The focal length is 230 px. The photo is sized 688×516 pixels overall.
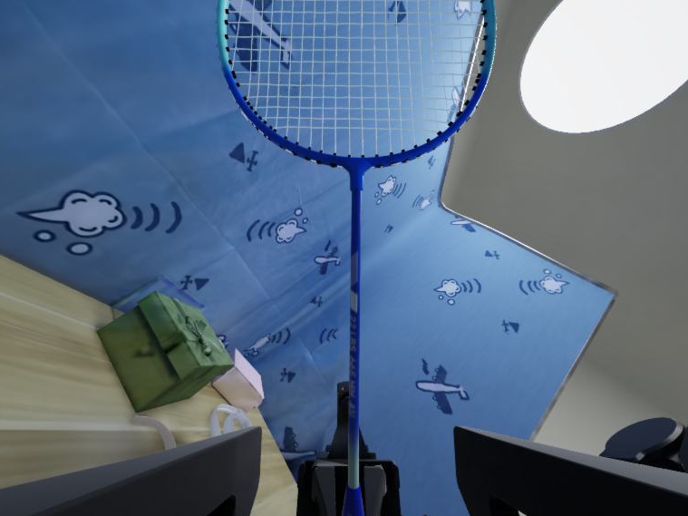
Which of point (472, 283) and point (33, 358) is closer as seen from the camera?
point (33, 358)

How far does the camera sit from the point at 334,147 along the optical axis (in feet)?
1.934

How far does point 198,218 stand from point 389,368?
2.291 ft

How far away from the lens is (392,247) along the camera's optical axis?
1079mm

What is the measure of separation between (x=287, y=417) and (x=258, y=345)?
26.7 centimetres

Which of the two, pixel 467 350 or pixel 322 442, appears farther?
pixel 467 350

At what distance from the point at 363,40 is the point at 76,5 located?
1.454ft

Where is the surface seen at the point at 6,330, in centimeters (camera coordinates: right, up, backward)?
(-37.3, -8.1, -25.5)

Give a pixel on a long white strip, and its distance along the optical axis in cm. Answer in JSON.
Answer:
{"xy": [229, 424], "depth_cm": 48.5}

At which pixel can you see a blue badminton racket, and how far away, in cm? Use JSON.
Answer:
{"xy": [359, 166], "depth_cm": 16.1}

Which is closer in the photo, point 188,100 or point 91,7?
point 91,7

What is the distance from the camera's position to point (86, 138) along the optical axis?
31.1cm

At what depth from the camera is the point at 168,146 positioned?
37.4cm

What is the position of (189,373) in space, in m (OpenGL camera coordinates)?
(-0.233, -0.175, -0.347)

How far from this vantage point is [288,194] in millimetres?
575

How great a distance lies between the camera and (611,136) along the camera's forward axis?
1176 mm

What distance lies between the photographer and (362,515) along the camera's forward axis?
0.148 metres

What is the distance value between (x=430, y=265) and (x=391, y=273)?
0.169 metres

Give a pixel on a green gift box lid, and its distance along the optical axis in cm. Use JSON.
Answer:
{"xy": [171, 322], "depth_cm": 37.5}

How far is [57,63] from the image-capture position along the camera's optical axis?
265 mm
